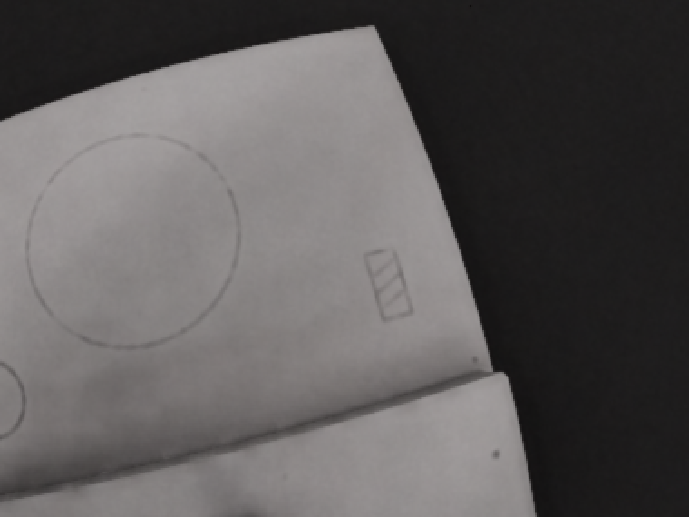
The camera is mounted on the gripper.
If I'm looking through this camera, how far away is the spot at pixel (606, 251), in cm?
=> 16.7 cm
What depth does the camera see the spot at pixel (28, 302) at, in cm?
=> 12.7 cm
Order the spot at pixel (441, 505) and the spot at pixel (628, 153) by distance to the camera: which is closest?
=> the spot at pixel (441, 505)
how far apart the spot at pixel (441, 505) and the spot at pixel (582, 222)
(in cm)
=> 10.3 cm
